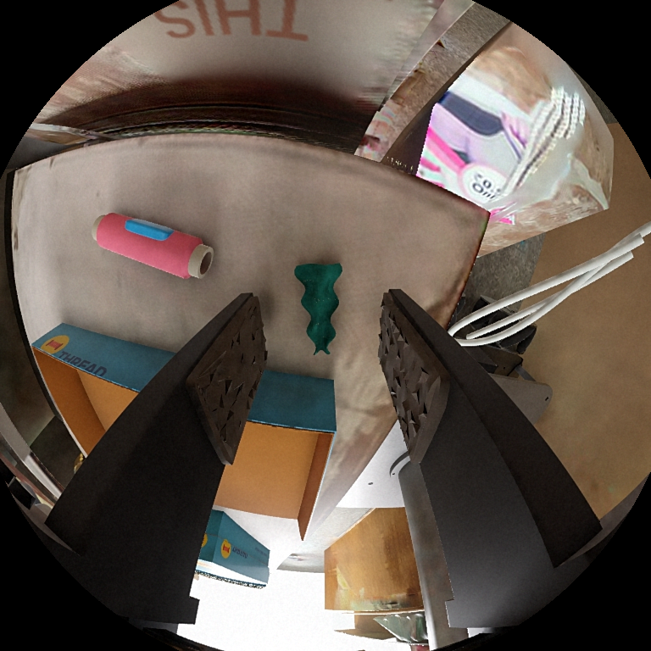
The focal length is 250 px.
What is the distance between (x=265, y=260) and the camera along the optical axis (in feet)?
0.300

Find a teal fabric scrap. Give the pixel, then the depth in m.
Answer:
(325, 306), 0.097 m

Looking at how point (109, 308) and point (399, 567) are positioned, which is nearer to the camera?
point (109, 308)

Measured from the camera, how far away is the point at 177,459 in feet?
0.098

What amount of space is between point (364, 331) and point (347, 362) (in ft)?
0.056

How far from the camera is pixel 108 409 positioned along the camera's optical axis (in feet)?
0.428

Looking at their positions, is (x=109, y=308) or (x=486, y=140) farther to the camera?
(x=486, y=140)

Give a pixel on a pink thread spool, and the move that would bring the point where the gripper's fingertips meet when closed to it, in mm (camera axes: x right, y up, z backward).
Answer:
(186,254), offset (-48, 26, 7)

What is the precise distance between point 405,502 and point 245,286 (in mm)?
487

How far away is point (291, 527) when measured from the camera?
211 mm

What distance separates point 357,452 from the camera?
14.1 centimetres

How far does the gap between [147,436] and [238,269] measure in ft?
0.257

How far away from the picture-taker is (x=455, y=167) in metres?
0.162

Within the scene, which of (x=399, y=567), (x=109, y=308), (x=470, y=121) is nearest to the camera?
(x=109, y=308)

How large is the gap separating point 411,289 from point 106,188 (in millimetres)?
152

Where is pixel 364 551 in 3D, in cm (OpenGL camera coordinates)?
(22.9, -134.4, -101.2)

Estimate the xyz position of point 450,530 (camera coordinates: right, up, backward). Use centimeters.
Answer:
(2.1, -3.4, -2.7)

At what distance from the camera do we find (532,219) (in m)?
0.193

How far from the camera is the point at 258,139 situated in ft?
0.232
